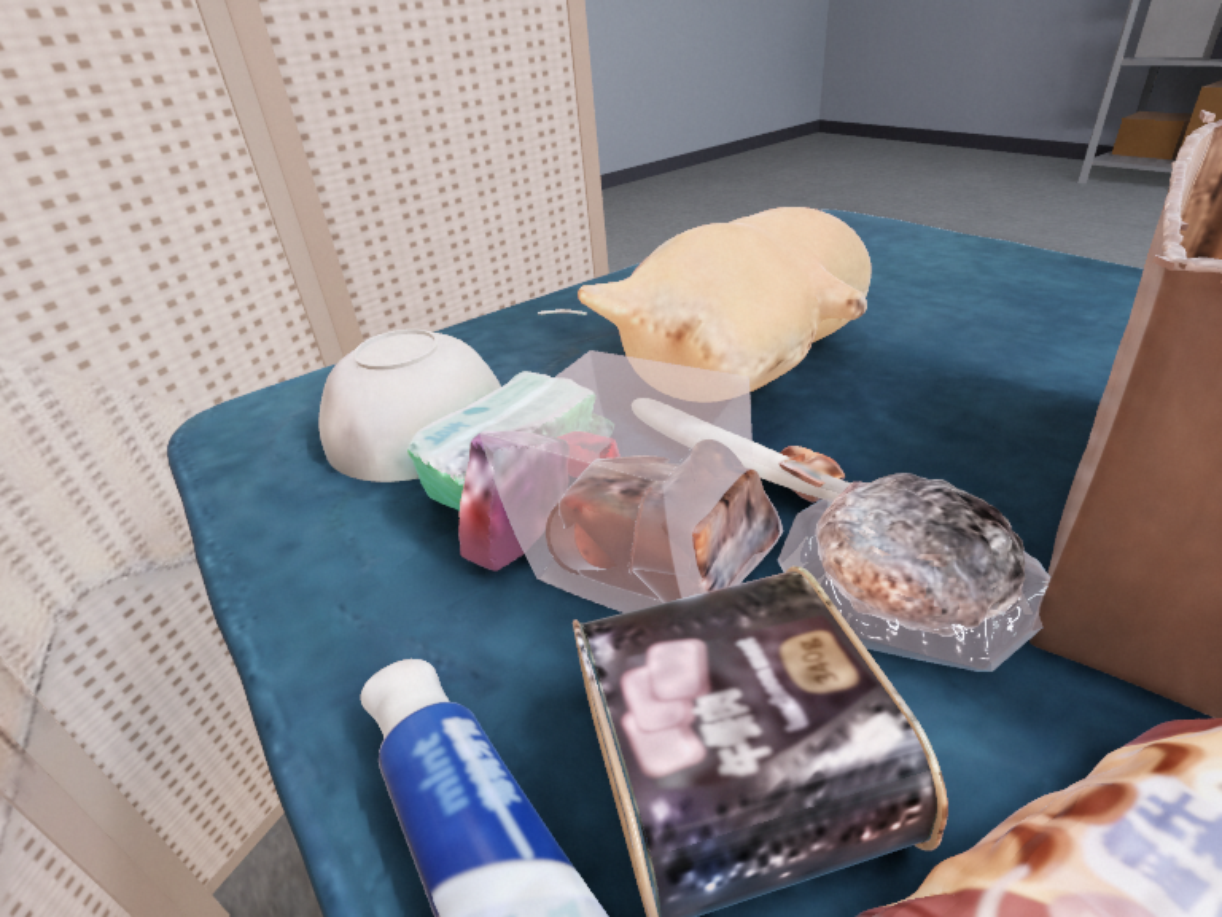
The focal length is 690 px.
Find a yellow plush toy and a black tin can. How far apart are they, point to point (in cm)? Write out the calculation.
Yellow plush toy: pixel (758, 320), depth ≈ 37.1 cm
Black tin can: pixel (692, 696), depth ≈ 20.7 cm
Gap in the image plane ≈ 15.6 cm
Depth gap = 37.1 − 20.7 = 16.4 cm
Distance = √(gap in the image plane² + depth gap²) = √(15.6² + 16.4²) = 22.6 cm
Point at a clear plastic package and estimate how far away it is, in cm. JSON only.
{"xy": [642, 500], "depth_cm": 24.3}
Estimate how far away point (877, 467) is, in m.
0.376
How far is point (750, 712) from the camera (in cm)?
20.1
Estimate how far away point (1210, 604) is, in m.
0.222
